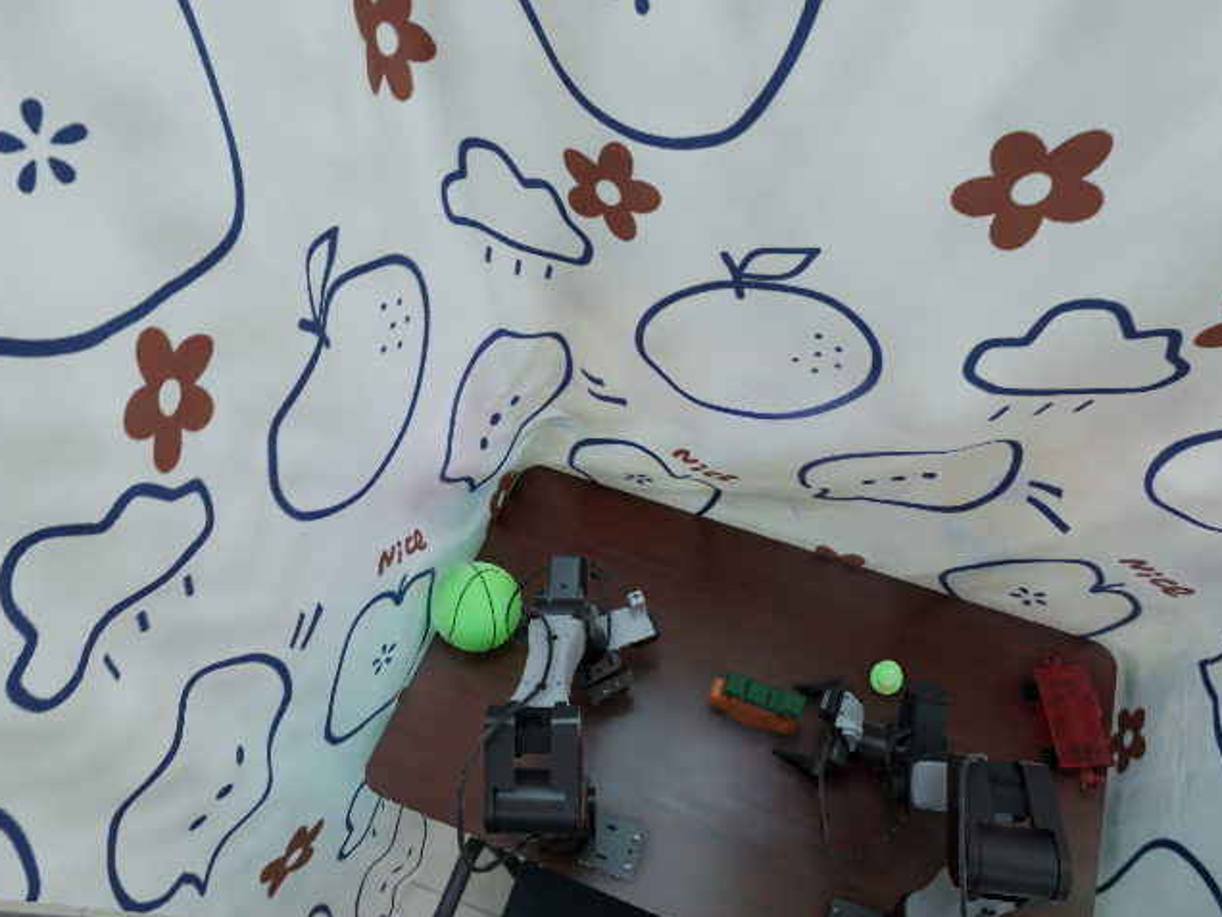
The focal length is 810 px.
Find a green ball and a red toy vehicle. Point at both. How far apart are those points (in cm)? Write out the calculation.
Green ball: at (477, 608), depth ~ 117.1 cm
Red toy vehicle: at (1088, 735), depth ~ 113.6 cm
Gap in the image plane ~ 88.5 cm
Depth gap = 117.1 - 113.6 = 3.5 cm
Distance = sqrt(gap in the image plane**2 + depth gap**2) = sqrt(88.5**2 + 3.5**2) = 88.6 cm
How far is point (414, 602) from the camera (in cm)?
113.7
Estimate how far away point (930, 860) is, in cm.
110.1
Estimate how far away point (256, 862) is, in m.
1.02
